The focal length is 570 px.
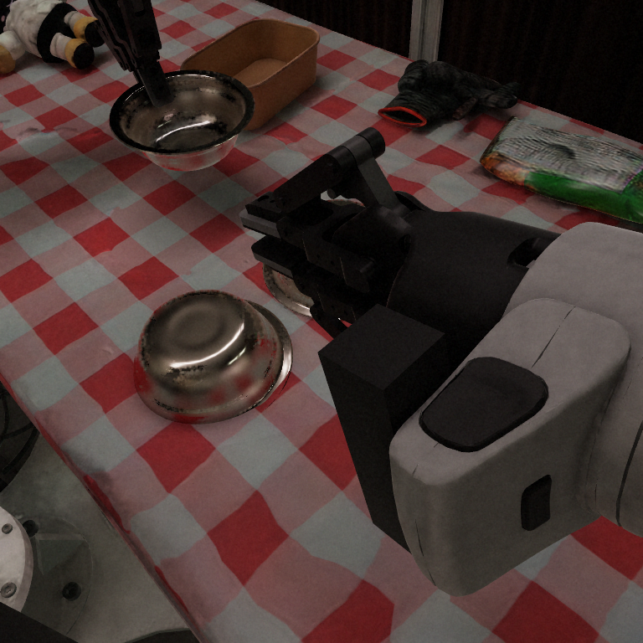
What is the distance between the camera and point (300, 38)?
70.9 cm

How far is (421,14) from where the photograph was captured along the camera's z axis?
0.815 m

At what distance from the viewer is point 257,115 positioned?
0.645 meters

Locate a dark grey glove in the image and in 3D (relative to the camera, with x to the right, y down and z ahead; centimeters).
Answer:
[429,83], at (12.5, -27.4, 65.7)

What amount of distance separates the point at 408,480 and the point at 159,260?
1.416 ft

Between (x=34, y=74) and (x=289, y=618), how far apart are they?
76.2cm

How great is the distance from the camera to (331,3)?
95.1 cm

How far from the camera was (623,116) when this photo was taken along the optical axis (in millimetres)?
800

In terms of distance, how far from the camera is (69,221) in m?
0.570

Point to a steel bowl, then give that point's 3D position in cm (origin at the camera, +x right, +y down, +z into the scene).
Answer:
(217, 115), at (-10.5, -20.8, 57.7)

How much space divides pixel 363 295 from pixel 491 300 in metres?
0.084

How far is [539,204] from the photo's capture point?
547mm

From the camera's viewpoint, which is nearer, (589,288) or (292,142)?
(589,288)

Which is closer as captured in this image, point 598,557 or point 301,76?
point 598,557

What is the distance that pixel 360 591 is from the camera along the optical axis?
0.337 metres

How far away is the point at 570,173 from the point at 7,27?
0.741 meters

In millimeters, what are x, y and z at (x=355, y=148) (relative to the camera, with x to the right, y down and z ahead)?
(13, -66, 217)

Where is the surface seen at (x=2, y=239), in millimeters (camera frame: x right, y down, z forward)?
(-309, -79, 555)

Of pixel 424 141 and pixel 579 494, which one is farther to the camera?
pixel 424 141
